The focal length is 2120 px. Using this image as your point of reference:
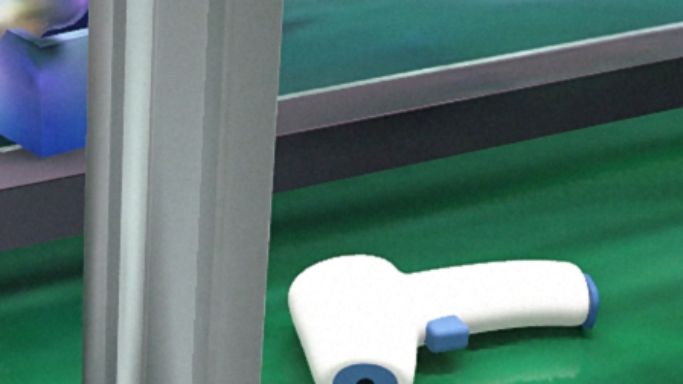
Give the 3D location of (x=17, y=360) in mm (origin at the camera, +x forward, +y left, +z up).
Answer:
(903, 138, -72)

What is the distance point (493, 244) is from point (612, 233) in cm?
6.3

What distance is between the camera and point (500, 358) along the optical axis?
93.2cm

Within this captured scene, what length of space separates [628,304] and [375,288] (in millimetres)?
140

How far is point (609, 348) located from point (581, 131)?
23.6cm

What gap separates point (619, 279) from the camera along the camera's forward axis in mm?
1007

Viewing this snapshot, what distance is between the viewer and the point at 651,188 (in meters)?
1.101

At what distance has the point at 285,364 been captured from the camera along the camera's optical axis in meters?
0.915

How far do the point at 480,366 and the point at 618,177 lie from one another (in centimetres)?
21.9

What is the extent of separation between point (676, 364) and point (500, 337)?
0.256 ft

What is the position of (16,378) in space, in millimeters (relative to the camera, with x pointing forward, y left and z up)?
(890, 137, -78)

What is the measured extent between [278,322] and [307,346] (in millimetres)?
60

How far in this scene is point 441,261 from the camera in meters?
1.011

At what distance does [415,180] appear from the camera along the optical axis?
1.090 metres

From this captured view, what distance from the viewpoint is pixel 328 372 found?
866 mm

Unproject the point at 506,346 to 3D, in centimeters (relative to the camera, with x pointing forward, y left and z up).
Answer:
(94.2, -7.3, -6.9)

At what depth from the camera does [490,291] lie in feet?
3.064

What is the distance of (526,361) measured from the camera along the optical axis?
93.1cm
